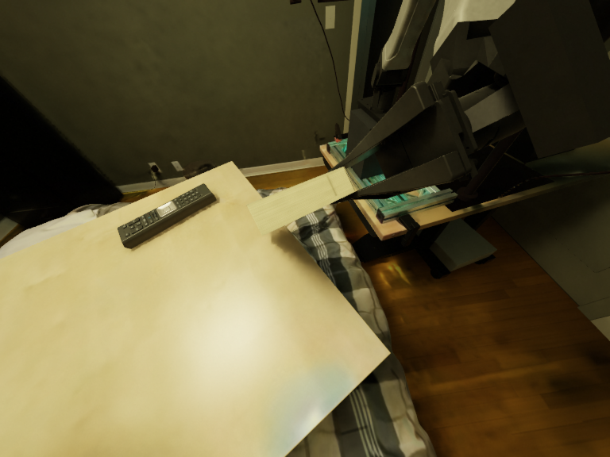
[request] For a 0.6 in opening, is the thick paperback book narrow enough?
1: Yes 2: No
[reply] 2
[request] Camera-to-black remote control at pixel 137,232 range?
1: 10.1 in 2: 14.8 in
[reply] 2
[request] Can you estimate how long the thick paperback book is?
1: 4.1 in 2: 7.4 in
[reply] 1
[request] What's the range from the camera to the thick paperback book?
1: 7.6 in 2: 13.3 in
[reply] 1
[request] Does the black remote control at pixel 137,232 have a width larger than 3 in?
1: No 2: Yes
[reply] 1
